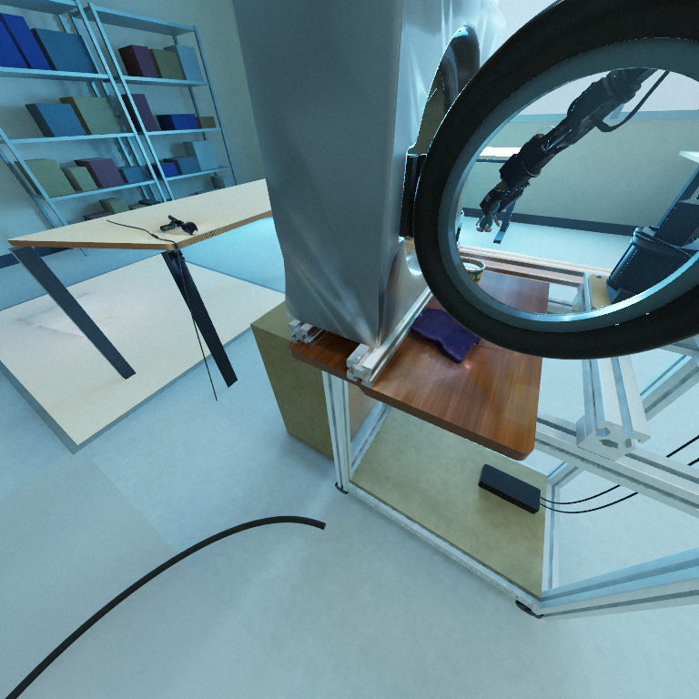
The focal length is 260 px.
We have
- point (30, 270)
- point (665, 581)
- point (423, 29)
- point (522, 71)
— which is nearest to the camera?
point (522, 71)

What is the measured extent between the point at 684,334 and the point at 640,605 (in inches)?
21.89

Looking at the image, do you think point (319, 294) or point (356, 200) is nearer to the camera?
point (356, 200)

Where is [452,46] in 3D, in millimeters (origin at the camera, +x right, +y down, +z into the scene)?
(123, -360, 312)

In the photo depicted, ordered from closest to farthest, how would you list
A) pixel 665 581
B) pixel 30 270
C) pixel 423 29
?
pixel 423 29 → pixel 665 581 → pixel 30 270

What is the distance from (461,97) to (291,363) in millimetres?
655

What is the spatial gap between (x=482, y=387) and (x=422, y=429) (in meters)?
0.68

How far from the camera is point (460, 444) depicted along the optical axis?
0.94 m

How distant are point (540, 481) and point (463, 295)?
2.905 ft

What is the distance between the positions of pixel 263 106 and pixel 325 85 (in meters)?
0.07

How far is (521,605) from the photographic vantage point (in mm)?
697

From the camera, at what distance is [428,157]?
0.23 meters

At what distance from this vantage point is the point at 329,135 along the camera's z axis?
0.23 meters

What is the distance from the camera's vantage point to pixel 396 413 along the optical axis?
3.428 ft

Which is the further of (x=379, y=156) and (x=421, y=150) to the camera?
(x=421, y=150)

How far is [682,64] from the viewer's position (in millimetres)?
135

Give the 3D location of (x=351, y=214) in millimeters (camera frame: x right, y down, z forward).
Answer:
(2, -138, 268)

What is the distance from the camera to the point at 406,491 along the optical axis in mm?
828

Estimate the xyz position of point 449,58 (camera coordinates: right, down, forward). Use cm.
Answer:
(12.2, -35.5, 31.9)

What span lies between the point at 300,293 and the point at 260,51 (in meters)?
0.23

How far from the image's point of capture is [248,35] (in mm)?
222

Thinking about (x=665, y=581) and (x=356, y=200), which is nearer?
(x=356, y=200)

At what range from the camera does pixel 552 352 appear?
0.24 m
